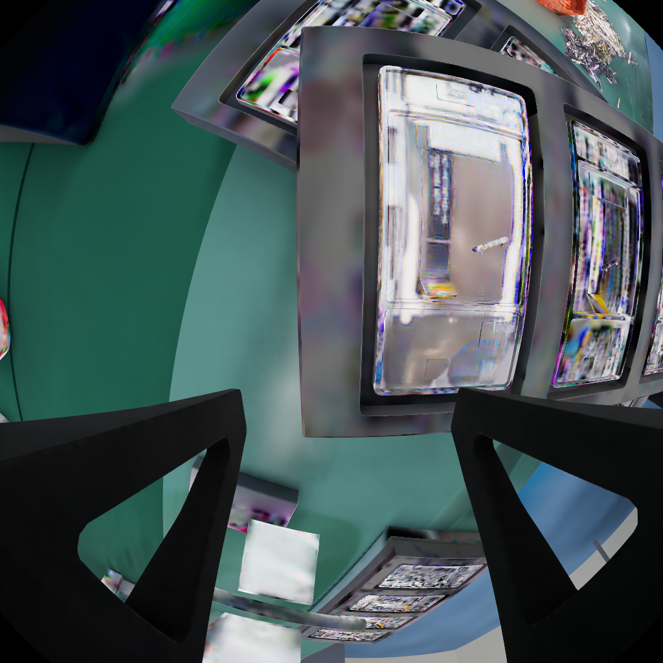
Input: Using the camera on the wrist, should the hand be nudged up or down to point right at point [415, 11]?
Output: Camera frame says up.
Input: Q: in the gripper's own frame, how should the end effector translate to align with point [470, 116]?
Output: About 57 mm right and 106 mm up.
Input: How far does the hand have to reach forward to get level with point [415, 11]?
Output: 87 mm in the pointing direction.
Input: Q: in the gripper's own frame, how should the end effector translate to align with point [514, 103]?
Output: It needs 83 mm right and 121 mm up.
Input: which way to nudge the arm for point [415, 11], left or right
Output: Should be right.
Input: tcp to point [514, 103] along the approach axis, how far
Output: That'd be 56 mm.
